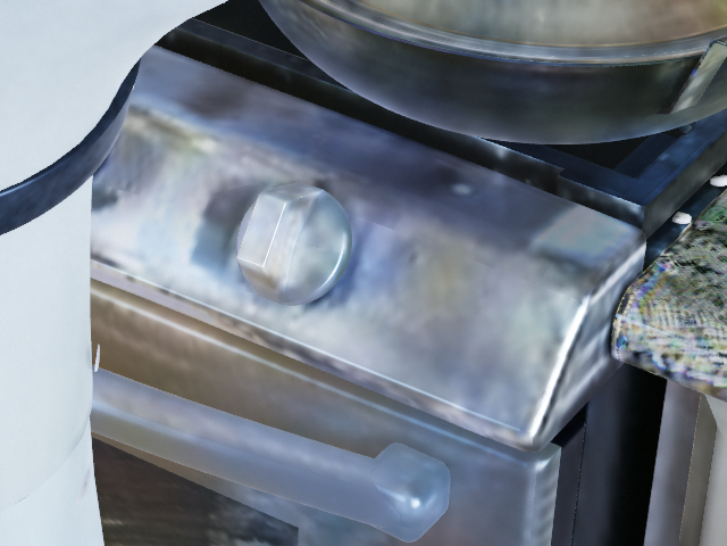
### how far away is the stove knob seen at (276, 237) from pixel (574, 71)
Measure in centimetres. Answer in JSON.
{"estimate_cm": 14.0}

### I'm trying to figure out if the stove knob seen at (276, 237) or pixel (22, 99) is closer to the camera. Which? Answer in JSON.
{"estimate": "pixel (22, 99)"}

### depth of the dark pan seen at (584, 110)
Measure in centimetres. Answer in JSON.
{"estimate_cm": 83.6}

